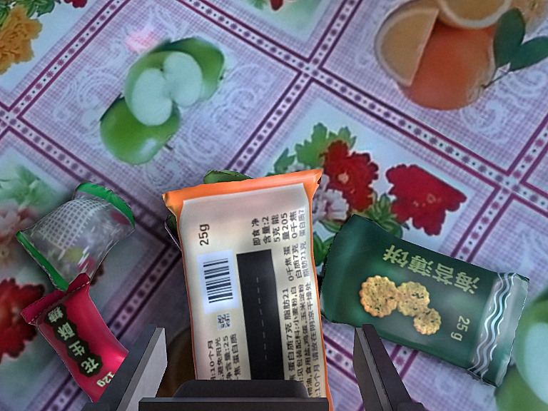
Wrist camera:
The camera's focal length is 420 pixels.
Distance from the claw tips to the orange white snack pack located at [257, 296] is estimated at 2.1 centimeters.
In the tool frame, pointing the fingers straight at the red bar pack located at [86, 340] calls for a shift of 8.0 centimeters to the left and 1.2 centimeters down.
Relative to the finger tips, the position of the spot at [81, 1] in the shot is higher.
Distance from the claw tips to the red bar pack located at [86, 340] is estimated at 8.4 centimeters.
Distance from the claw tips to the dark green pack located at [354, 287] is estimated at 6.4 centimeters.
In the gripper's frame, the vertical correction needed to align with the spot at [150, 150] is 6.5 centimeters up.
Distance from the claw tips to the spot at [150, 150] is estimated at 12.6 centimeters.
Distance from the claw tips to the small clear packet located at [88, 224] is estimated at 10.6 centimeters.
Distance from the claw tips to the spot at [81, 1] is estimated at 23.6 centimeters.
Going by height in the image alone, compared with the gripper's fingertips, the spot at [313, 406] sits lower.
